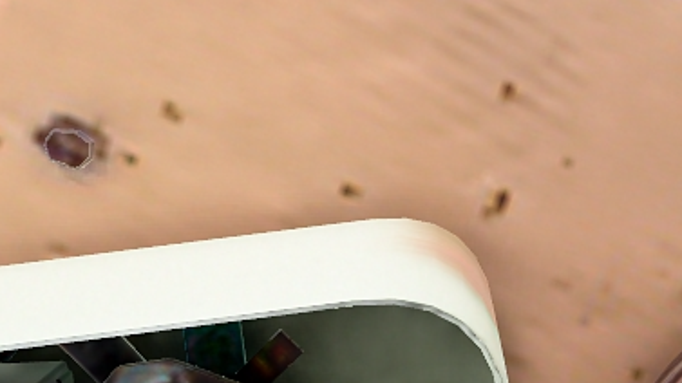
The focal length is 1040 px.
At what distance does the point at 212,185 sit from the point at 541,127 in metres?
0.07

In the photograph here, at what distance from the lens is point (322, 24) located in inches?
8.44

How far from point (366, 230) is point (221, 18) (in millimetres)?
54

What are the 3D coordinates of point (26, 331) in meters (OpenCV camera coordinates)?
(-0.045, 0.020, 0.158)

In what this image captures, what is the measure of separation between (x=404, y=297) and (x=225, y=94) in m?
0.08

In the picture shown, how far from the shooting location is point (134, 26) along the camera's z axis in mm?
217

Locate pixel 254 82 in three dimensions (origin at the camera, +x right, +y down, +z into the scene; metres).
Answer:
(-0.018, -0.023, 0.217)

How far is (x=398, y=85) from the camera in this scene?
215 mm

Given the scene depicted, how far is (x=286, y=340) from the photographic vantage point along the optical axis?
19.7cm

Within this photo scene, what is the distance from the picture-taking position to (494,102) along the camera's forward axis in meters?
0.21

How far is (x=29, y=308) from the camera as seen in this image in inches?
6.88

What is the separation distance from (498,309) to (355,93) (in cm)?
5.5

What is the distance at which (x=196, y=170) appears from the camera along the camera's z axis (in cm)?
22.0

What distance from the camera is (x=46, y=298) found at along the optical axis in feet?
0.59

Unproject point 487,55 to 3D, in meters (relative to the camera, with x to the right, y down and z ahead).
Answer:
(0.030, -0.028, 0.213)

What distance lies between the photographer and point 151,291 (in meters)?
0.17

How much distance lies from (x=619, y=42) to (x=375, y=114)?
0.05 m
